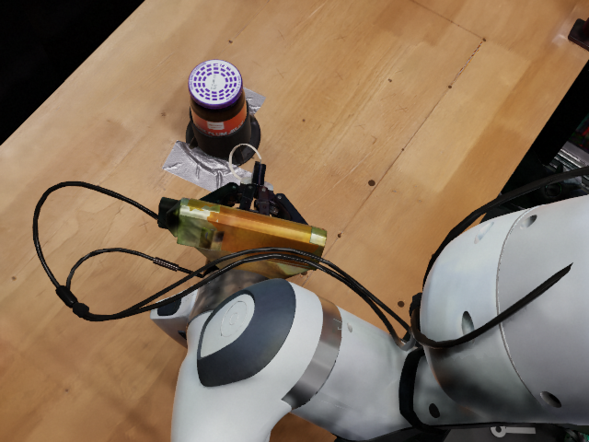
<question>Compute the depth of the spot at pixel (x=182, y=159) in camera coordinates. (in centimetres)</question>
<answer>Around 96.6 centimetres</answer>
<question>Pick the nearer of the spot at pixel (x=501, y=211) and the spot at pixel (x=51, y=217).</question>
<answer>The spot at pixel (x=51, y=217)</answer>
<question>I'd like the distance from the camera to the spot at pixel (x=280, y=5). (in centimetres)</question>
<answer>Around 106.6 centimetres</answer>
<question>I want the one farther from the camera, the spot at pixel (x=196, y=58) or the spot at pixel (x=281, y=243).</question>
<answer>The spot at pixel (x=196, y=58)</answer>
